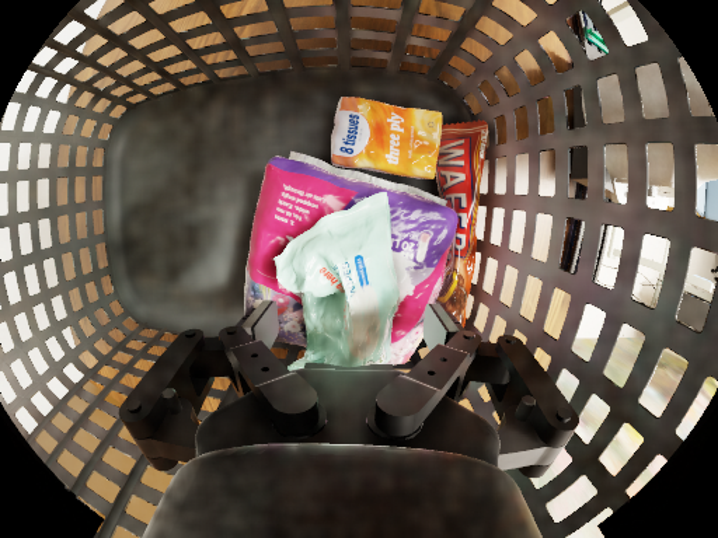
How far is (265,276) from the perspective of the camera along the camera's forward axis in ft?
0.528

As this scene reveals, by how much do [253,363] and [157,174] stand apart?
235mm

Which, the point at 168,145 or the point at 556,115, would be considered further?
the point at 168,145

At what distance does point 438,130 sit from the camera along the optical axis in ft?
0.544

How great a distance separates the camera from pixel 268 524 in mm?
17

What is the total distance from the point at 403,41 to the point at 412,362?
0.236 metres

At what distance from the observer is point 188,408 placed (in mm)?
65

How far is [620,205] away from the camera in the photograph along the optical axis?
0.225ft

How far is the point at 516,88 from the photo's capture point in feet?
0.666

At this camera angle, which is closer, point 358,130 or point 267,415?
point 267,415

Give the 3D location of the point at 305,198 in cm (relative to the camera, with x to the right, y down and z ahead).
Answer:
(-3.2, -4.1, 15.0)

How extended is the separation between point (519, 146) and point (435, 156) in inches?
2.38

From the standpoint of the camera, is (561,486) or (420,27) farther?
(420,27)

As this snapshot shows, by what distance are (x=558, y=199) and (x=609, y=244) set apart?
155.1 centimetres

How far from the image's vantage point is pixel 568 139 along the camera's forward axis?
0.301 feet

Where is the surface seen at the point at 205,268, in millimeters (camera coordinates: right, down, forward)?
(-143, -1, 221)

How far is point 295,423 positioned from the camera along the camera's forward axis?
55mm
